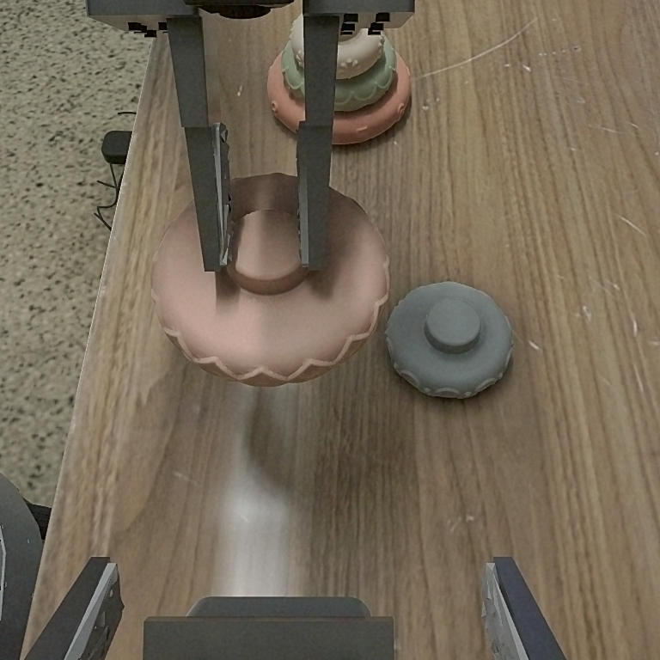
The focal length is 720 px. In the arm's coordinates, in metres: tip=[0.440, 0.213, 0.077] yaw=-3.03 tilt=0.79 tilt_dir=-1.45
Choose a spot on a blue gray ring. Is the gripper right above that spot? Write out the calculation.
Blue gray ring: at (459, 351)
Where the gripper would land: (316, 642)
Gap right in the picture ≈ 0.066 m
Gap up in the picture ≈ 0.123 m
Picture right, in the arm's axes = (cos(yaw), sin(yaw)) = (cos(-3.03), sin(-3.03)) = (-0.994, -0.111)
Picture up, in the arm's axes = (-sin(yaw), cos(yaw)) = (0.111, -0.994)
Move = gap right * picture right + gap up * picture up = 0.066 * (-0.994, -0.111) + 0.123 * (0.111, -0.994) = (-0.052, -0.130) m
New position = tip + move = (0.440, 0.213) + (-0.052, -0.130) = (0.388, 0.083) m
Distance to move = sqrt((-0.052)^2 + (-0.130)^2) = 0.140 m
Lined up (within 0.02 m)? 0.140 >= 0.02, so no
